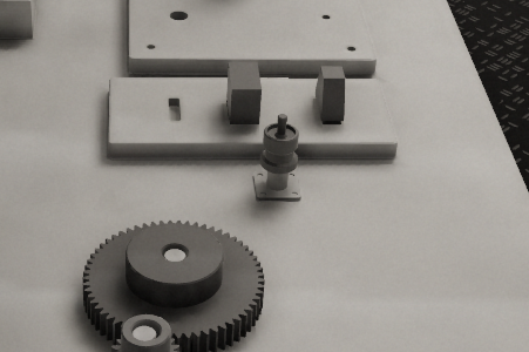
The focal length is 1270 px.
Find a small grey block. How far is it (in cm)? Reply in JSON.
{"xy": [245, 80], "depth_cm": 51.6}
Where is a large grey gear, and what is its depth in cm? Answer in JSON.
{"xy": [124, 269], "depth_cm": 43.9}
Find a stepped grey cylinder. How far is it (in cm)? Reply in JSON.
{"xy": [286, 140], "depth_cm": 48.0}
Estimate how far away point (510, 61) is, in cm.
60.3
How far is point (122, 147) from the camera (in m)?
0.507
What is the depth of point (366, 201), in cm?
49.6
